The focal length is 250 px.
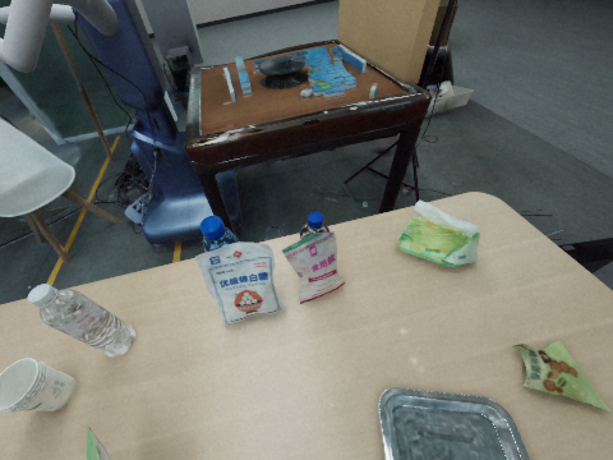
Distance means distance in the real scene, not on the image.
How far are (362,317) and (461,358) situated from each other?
0.17 meters

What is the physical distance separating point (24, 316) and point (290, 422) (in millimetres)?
657

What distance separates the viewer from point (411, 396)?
0.43 m

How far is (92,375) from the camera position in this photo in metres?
0.43

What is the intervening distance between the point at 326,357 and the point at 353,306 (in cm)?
11.7

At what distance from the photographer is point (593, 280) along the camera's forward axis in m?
0.59

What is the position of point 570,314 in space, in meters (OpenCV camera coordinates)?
(0.468, 0.155, 0.541)

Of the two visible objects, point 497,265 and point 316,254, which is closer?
point 316,254

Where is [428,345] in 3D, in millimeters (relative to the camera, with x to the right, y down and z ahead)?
(211, 209, 496)

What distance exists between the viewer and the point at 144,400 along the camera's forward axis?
41.3 cm

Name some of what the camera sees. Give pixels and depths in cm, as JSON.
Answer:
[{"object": "small green snack bag", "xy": [565, 377], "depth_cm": 45.0}, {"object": "blue bottle", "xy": [211, 245], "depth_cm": 42.1}, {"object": "clear bottle", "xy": [118, 336], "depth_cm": 42.9}, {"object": "green tissue pack", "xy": [461, 248], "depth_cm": 56.0}]

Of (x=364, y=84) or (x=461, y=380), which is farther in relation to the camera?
(x=364, y=84)

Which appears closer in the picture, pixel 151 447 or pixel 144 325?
pixel 151 447

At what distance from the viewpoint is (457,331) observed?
51.4cm

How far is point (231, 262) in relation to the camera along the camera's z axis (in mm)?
432

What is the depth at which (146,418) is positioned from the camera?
397 millimetres

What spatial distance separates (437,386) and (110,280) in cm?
72.8

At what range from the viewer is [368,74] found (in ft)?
4.07
